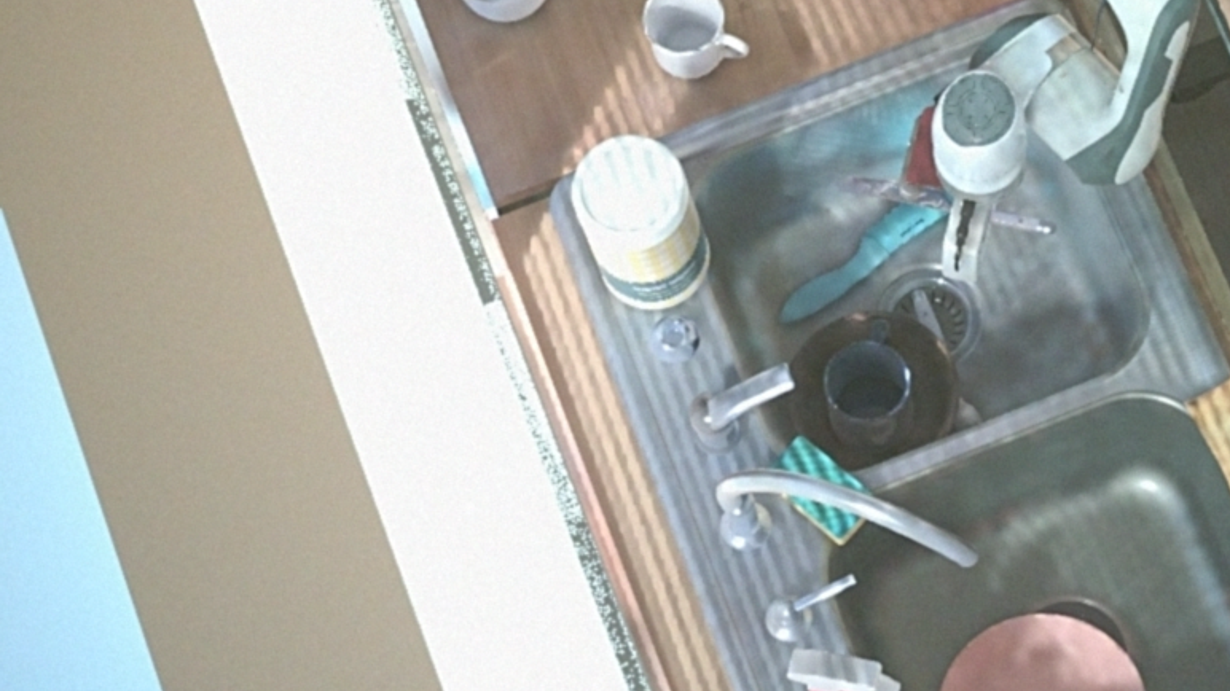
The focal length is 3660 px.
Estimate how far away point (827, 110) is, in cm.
367.6
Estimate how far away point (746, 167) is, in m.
3.71
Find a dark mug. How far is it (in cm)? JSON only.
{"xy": [865, 398], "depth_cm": 375.5}
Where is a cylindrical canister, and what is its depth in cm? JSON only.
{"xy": [647, 212], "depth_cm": 343.5}
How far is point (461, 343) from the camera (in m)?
1.88
